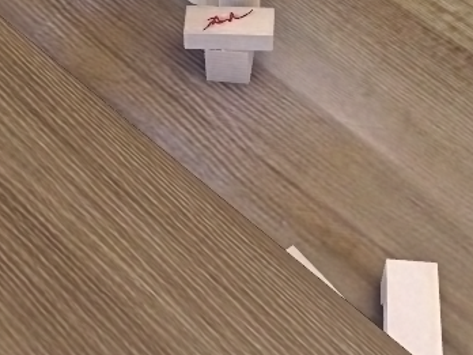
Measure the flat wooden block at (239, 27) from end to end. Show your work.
Real span ≈ 6.0 cm
Edges: (184, 26), (273, 29)
Span in the image = √((273 - 184)² + (29 - 26)²) = 89 px
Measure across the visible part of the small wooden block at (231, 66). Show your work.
Real span ≈ 3.2 cm
Edges: (205, 65), (251, 67)
Span in the image = √((251 - 205)² + (67 - 65)²) = 46 px
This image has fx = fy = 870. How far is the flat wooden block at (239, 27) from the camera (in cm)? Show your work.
Distance from the camera = focal length × real span / span in the image = 870 × 6.0 / 89 = 58.7 cm
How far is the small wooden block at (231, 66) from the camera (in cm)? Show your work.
Distance from the camera = focal length × real span / span in the image = 870 × 3.2 / 46 = 60.5 cm
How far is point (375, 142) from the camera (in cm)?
58.8
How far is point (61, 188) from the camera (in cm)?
39.4
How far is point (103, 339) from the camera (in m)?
0.35
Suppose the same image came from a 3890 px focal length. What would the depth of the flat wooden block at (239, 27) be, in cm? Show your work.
Distance from the camera = focal length × real span / span in the image = 3890 × 6.0 / 89 = 262.2 cm
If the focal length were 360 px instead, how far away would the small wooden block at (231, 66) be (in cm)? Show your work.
Distance from the camera = focal length × real span / span in the image = 360 × 3.2 / 46 = 25.0 cm
